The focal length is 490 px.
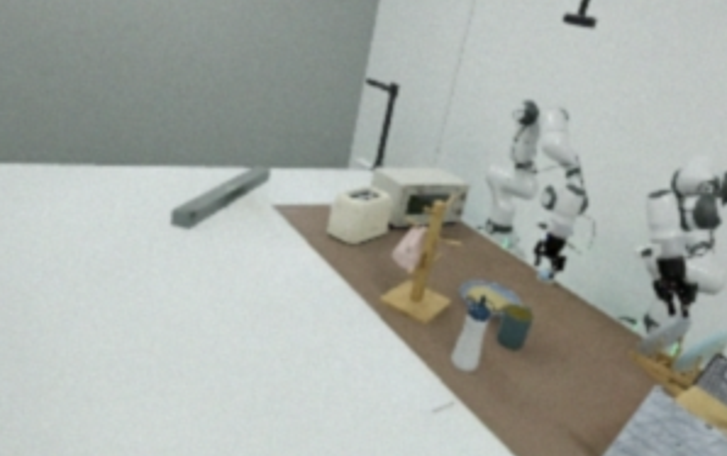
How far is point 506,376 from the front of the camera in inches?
47.65

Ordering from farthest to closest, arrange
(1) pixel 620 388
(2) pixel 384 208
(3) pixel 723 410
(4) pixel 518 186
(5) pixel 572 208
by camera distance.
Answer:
(4) pixel 518 186, (2) pixel 384 208, (5) pixel 572 208, (1) pixel 620 388, (3) pixel 723 410

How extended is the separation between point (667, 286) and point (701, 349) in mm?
189

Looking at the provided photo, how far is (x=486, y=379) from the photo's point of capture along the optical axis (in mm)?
1191

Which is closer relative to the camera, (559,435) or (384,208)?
(559,435)

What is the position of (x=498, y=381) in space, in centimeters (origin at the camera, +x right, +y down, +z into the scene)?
(33.6, 38.0, 118.9)

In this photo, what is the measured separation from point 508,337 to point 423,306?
0.863ft

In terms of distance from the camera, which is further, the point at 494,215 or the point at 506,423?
the point at 494,215

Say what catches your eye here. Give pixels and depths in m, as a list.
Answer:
- cream toaster (369, 218): 1.766 m
- wooden mug rack (420, 298): 1.452 m
- long grey bar (196, 206): 1.724 m

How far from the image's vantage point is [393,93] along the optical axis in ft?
8.263

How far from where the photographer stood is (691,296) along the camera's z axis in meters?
1.203

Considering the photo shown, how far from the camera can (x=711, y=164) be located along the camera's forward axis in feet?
4.678

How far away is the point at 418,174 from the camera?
6.713ft

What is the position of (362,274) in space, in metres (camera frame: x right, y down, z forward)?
(0.005, 0.147, 1.585)

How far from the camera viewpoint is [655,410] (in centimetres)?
84.9

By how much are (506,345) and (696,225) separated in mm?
630

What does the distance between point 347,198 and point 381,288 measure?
0.375m

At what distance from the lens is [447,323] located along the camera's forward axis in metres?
1.399
